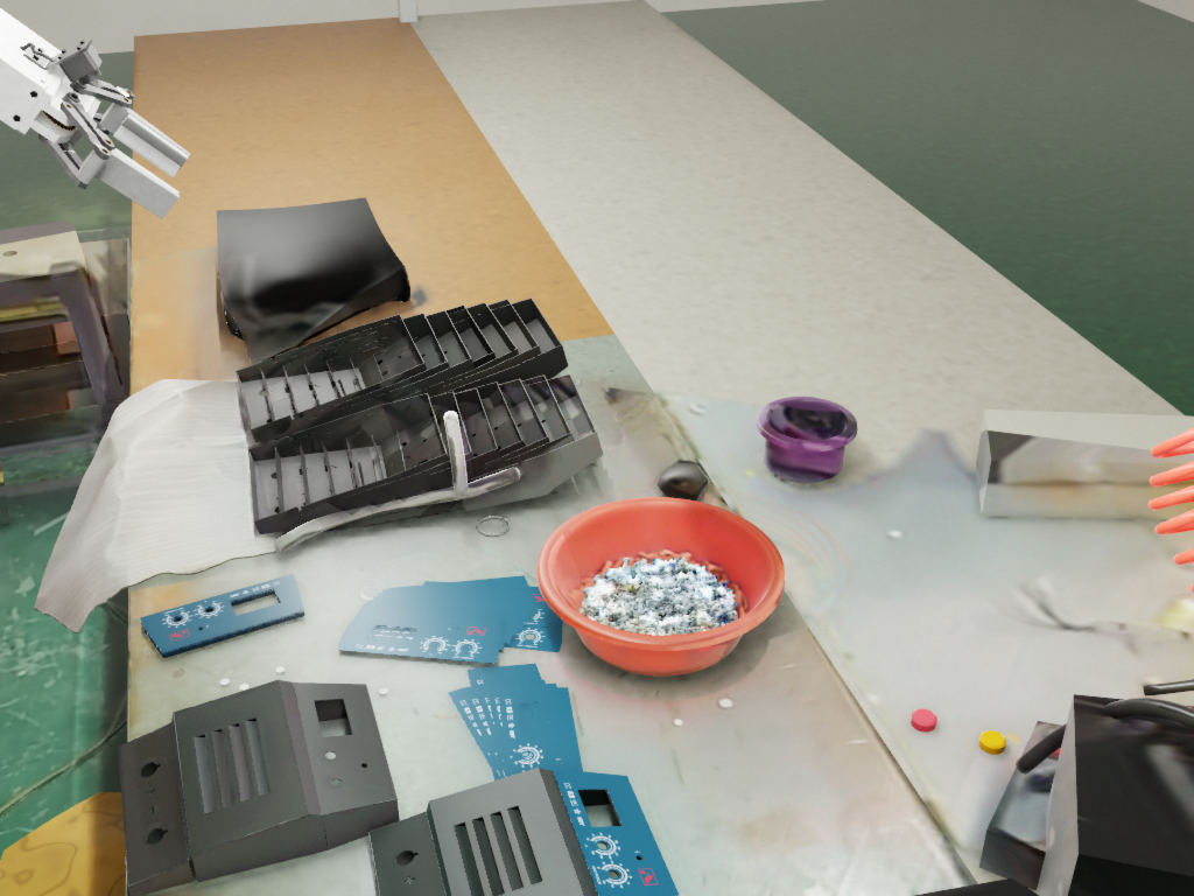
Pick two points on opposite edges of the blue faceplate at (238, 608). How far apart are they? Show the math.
Real size ~ 14.3 cm
Opposite edges: (150, 635), (299, 591)
Apparent size = sqrt((299 - 150)**2 + (635 - 591)**2) = 155 px
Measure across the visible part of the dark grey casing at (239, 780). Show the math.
Real size ~ 20.7 cm
Opposite edges: (122, 810), (382, 745)
Apparent size = sqrt((382 - 122)**2 + (810 - 745)**2) = 268 px
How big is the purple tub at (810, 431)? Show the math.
Real size ~ 9.7 cm
Opposite edges: (764, 440), (852, 440)
Apparent size = 852 - 764 = 88 px
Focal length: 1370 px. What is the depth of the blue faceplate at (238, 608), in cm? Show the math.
Distance = focal length * real size / apparent size = 1370 * 14.3 / 155 = 126.4 cm
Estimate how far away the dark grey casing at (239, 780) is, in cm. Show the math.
Distance = focal length * real size / apparent size = 1370 * 20.7 / 268 = 105.8 cm
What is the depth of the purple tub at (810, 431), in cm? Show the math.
Distance = focal length * real size / apparent size = 1370 * 9.7 / 88 = 151.0 cm
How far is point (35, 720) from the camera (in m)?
2.290
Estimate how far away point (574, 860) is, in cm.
99.3
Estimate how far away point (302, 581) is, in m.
1.364
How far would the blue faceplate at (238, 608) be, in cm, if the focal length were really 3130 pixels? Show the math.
Distance = focal length * real size / apparent size = 3130 * 14.3 / 155 = 288.8 cm
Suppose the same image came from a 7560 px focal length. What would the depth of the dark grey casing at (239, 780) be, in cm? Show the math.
Distance = focal length * real size / apparent size = 7560 * 20.7 / 268 = 583.9 cm
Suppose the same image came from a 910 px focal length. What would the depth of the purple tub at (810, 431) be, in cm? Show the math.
Distance = focal length * real size / apparent size = 910 * 9.7 / 88 = 100.3 cm
